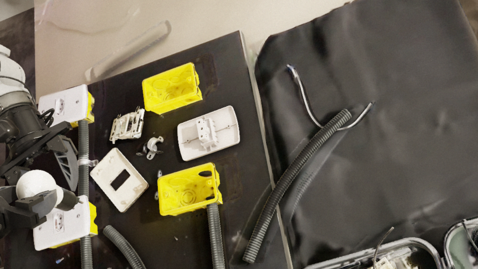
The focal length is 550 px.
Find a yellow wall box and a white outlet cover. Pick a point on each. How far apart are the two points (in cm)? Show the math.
Yellow wall box: at (158, 94), depth ≈ 109.5 cm
White outlet cover: at (193, 145), depth ≈ 102.5 cm
Offset across the image ≈ 12.4 cm
Depth offset = 109.5 - 102.5 = 7.0 cm
Straight-line distance = √(offset across the image² + depth offset²) = √(12.4² + 7.0²) = 14.2 cm
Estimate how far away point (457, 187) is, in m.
0.86
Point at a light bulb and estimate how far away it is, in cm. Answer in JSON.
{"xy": [43, 181], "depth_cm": 83.9}
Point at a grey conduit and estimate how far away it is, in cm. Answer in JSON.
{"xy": [213, 206], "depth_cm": 94.4}
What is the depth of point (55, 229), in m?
1.01
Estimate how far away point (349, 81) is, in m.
0.98
